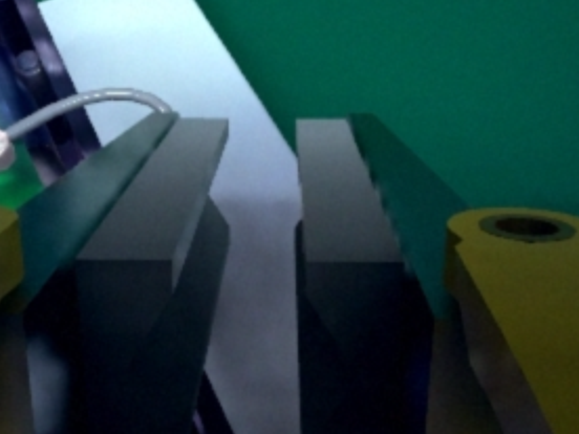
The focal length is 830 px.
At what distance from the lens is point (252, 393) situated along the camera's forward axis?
147 mm

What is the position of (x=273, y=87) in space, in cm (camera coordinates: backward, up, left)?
(-19.0, 2.9, 0.4)

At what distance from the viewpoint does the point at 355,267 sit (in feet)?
0.209

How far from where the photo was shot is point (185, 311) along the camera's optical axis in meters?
0.090

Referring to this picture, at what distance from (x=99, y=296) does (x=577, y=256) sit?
0.036 meters

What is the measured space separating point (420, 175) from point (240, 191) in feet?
0.275

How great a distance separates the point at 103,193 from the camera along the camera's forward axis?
0.079 meters

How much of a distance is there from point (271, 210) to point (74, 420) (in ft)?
0.347

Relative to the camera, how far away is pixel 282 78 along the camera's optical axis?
0.191 m

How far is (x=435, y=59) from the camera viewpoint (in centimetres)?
19.4

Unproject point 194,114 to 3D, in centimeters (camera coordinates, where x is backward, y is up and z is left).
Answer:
(-17.9, 2.2, 2.0)

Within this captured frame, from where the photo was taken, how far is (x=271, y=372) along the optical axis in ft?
0.489

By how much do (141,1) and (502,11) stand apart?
0.085m

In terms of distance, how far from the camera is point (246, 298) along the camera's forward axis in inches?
6.16

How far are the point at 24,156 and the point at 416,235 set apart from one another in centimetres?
7.4

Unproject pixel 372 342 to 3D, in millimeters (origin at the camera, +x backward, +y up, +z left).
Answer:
(-66, -10, -7)

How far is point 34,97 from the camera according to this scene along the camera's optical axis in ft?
0.510
